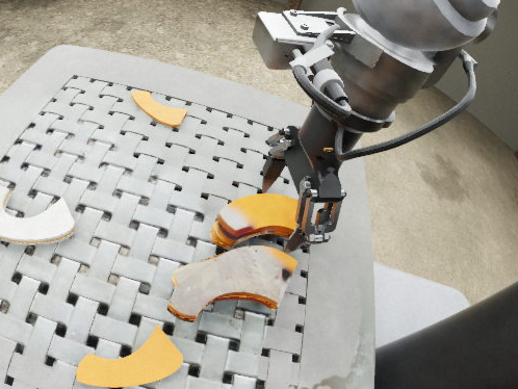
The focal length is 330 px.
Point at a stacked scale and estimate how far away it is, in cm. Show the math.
Pixel: (260, 267)
Endpoints: (174, 288), (293, 272)
Size in the image = √((293 - 174)² + (288 - 272)²) = 120 px
True size ≈ 11.5 cm
Depth = focal length × true size / size in the image = 330 × 11.5 / 120 = 31.6 cm
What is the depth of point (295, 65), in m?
0.136
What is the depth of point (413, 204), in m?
1.103
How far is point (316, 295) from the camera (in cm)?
36.3
